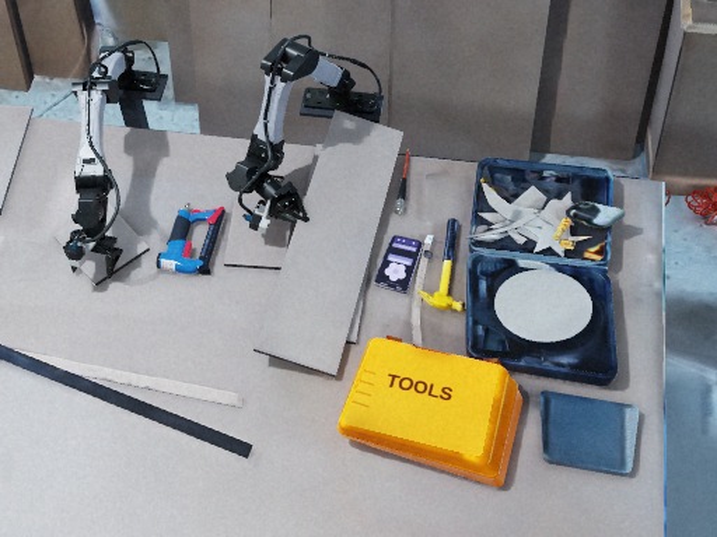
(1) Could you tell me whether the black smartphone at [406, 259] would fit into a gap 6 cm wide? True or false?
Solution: False
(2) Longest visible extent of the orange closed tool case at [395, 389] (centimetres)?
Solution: Roughly 38 cm
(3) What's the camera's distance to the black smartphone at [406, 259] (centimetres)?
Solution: Roughly 282 cm
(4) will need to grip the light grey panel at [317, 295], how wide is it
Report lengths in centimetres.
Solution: Roughly 20 cm
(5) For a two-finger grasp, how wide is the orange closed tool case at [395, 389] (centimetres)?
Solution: Roughly 26 cm
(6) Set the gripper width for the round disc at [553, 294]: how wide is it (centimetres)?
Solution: Roughly 23 cm
